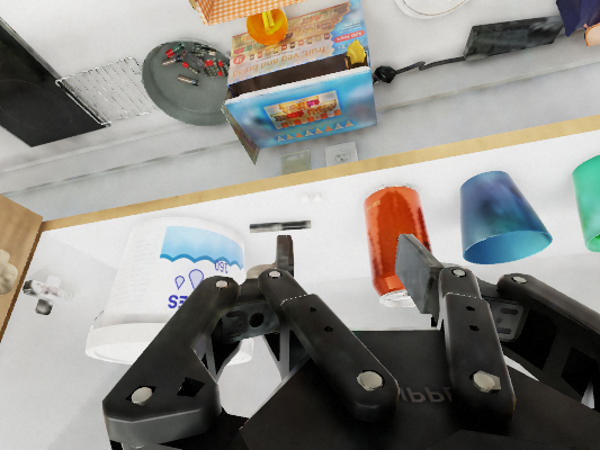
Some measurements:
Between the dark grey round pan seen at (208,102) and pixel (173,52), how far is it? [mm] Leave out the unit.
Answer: 165
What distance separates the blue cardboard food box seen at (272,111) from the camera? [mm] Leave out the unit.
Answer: 685
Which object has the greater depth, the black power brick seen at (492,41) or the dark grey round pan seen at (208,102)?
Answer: dark grey round pan
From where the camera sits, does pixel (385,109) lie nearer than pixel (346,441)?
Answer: no
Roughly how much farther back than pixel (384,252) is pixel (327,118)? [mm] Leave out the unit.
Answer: 379
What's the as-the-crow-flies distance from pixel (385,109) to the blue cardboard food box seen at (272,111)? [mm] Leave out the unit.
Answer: 299
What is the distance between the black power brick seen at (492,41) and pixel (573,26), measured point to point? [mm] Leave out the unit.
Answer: 136
